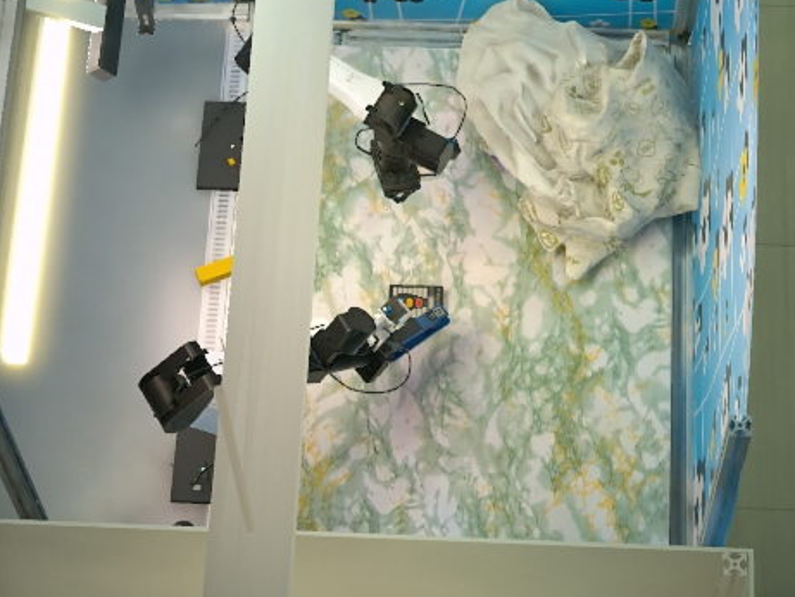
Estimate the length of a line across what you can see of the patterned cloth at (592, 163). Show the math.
True size ≈ 37.8 cm
Opposite edges: (519, 209), (693, 103)
Size in pixels = √((693 - 519)² + (209 - 103)²) = 204 px
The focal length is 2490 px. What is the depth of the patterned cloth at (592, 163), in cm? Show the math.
Distance = focal length · true size / size in pixels = 2490 · 37.8 / 204 = 461.4 cm
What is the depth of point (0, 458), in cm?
351.6
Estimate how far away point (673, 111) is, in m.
4.46
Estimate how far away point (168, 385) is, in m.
3.95
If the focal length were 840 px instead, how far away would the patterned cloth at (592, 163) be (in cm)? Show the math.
Distance = focal length · true size / size in pixels = 840 · 37.8 / 204 = 155.6 cm
